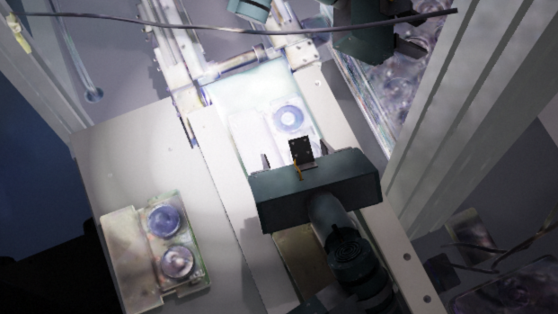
Query: Could you estimate how far the mottled round disc at <174, 255> is from the camera? (Unit: inches) A rough figure will do.
Result: 33
Query: What's the distance from my viewpoint to pixel <121, 259>? (Unit: inches) A rough figure will do.
Result: 33
Query: What's the z-distance of pixel <239, 10> from the camera? (Unit: inches) A rough figure will do.
Result: 32
Query: Tell me if pixel <21, 267> is beyond 20 in from the camera. Write 1 for yes and 0 for no.
Result: 1
Query: Please estimate how far pixel <121, 259> lies from the mottled round disc at <174, 255>. (Unit: inches) A rough figure will do.
Result: 3
Query: Find the distance between pixel <167, 260> and the camera. (Unit: inches) A rough figure will do.
Result: 33
Query: What's the distance to pixel <325, 237> from the camera position? (Unit: inches) A rough figure will do.
Result: 24
